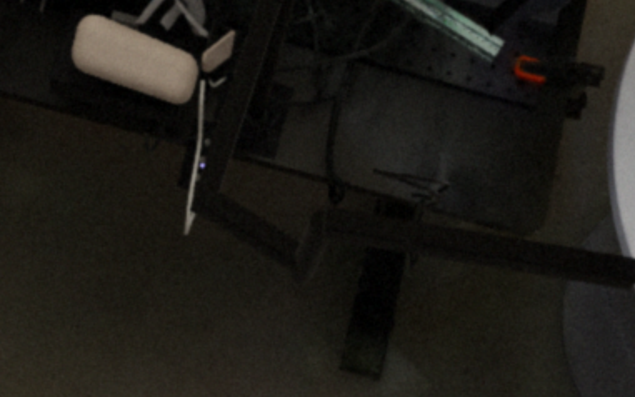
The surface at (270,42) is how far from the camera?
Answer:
1.50 meters
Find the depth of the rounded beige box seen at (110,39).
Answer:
1.56 meters
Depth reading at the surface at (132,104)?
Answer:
1.67 meters
